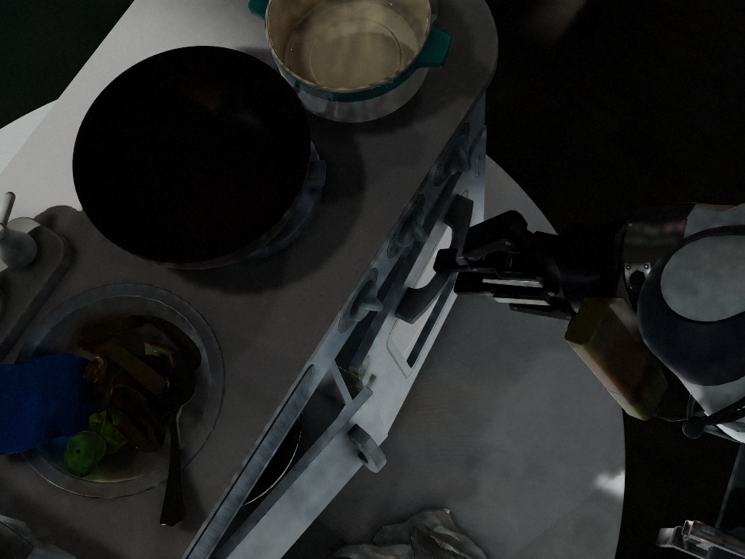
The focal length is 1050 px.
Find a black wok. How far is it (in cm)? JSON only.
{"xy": [185, 154], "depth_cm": 81.2}
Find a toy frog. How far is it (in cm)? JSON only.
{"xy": [82, 462], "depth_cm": 76.1}
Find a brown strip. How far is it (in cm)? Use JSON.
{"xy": [123, 360], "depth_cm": 81.0}
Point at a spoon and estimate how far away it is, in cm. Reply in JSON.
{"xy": [179, 395], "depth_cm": 80.1}
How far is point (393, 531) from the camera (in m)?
1.161
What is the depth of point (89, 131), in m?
0.763
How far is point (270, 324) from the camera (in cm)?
79.2
